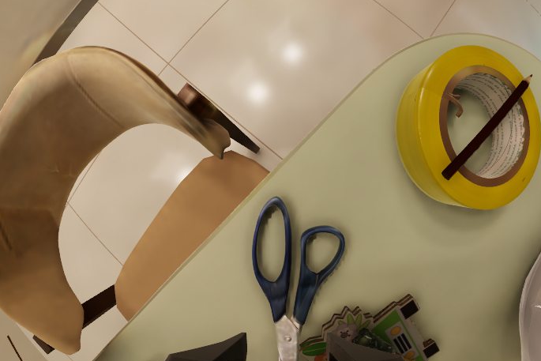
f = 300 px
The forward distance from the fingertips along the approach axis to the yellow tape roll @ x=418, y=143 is 1.0 cm.
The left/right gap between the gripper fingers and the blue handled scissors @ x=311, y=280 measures 1.7 cm to the right.
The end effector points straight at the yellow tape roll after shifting 8.3 cm to the right and 12.3 cm up.
